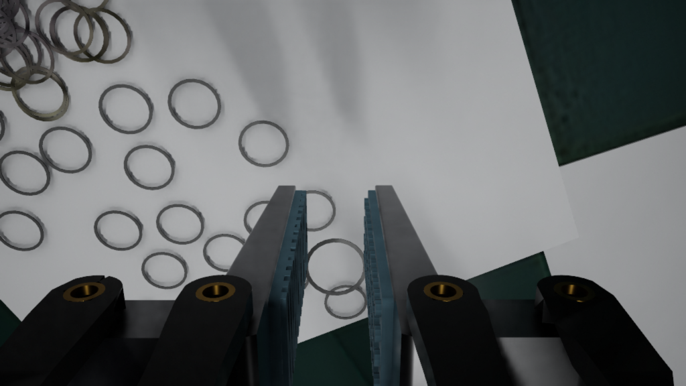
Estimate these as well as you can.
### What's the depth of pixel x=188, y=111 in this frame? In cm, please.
19.5

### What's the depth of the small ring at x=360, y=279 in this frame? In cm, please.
16.1

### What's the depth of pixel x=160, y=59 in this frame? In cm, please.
18.6

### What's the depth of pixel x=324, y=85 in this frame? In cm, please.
19.2

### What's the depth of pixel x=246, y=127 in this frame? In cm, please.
19.6

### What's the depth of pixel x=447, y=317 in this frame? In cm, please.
8.0

